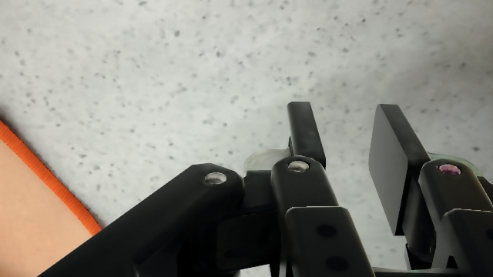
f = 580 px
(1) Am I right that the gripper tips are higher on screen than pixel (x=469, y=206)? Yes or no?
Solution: Yes
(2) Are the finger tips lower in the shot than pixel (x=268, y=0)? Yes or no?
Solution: Yes
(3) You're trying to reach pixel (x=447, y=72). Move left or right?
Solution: Right
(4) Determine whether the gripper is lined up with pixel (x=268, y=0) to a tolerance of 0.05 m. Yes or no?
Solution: Yes
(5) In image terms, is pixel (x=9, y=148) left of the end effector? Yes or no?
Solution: Yes
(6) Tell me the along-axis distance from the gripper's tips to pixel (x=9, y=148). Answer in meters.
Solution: 0.063 m
